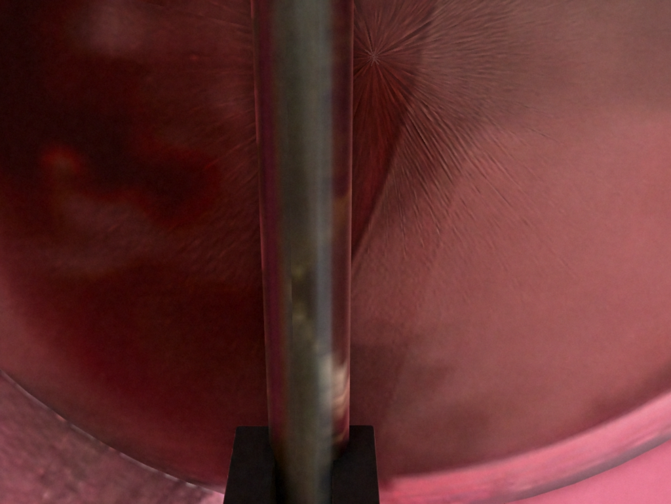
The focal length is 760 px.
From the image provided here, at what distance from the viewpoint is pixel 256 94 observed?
4.51 inches

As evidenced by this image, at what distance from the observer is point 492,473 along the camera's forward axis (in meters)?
0.18

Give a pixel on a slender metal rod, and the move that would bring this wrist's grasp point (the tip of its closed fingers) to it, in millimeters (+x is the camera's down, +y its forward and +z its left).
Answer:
[316,311], offset (-35, -29, -3)

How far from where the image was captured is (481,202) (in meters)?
0.15

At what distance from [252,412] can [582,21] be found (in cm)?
10.8

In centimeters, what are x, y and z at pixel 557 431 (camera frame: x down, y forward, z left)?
(4.1, 17.3, -5.1)

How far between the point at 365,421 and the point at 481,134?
0.232ft

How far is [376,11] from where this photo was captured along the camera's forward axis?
0.14 metres

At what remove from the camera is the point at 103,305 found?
164mm

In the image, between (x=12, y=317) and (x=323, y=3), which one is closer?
(x=323, y=3)

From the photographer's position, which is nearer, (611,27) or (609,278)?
(611,27)

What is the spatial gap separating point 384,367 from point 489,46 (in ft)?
0.23

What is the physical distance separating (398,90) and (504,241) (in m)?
0.04

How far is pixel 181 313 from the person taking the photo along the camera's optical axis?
0.16 metres

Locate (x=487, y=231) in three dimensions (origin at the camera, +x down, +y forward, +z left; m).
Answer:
(-0.004, 0.153, -0.031)

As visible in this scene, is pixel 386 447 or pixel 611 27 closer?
pixel 611 27

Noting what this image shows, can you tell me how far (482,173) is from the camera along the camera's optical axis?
0.487 ft

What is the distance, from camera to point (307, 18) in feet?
0.34
